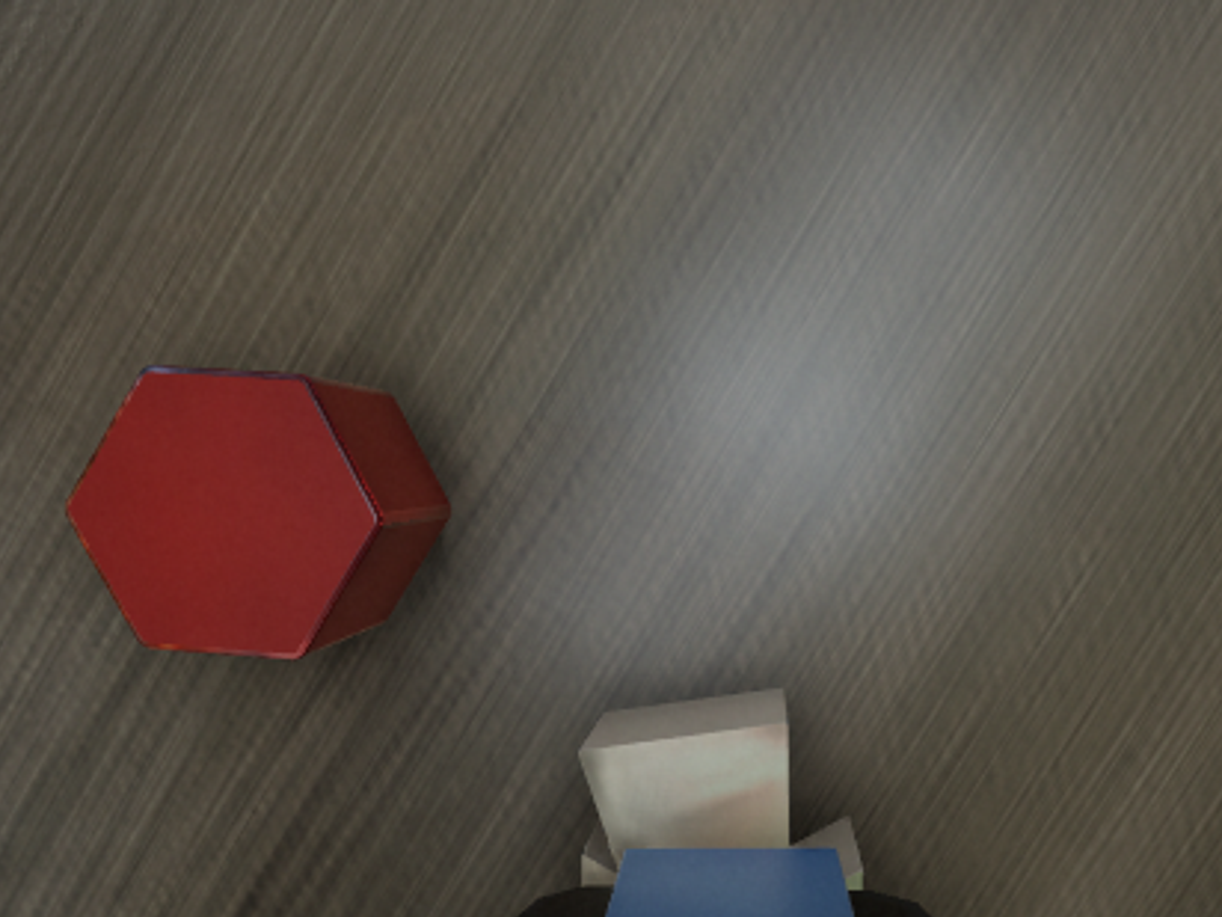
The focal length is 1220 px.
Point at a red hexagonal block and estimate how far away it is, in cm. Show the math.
Position in the image: (253, 497)
Endpoints: (68, 498), (441, 529)
Apparent size = sqrt((441 - 68)^2 + (529 - 498)^2) = 374 px
True size ≈ 5.4 cm
Distance from the camera = focal length * true size / apparent size = 1220 * 5.4 / 374 = 17.6 cm
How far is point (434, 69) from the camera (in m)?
0.204
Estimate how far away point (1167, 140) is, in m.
0.204
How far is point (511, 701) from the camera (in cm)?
21.3
